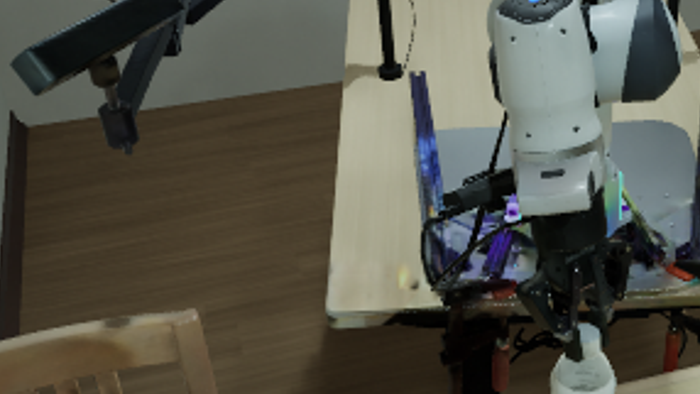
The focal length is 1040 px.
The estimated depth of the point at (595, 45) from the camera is 3 feet.
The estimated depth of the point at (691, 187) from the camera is 5 feet.
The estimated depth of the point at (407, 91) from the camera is 6 feet.
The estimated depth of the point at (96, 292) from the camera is 9 feet.
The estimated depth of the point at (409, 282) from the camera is 5 feet.
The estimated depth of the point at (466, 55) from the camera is 7 feet.
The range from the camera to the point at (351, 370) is 8 feet.
